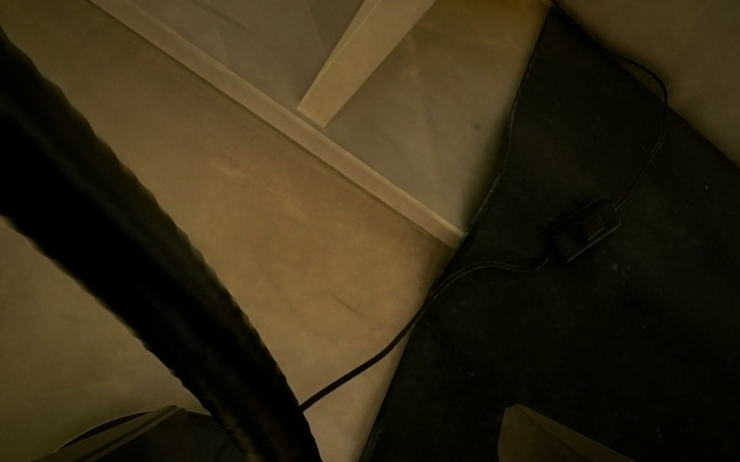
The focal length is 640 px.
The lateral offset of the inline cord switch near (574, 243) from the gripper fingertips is 12 cm to the right.
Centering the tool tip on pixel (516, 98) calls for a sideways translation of 10 cm to the right.
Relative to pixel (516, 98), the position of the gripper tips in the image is lower.
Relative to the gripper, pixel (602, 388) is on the right.
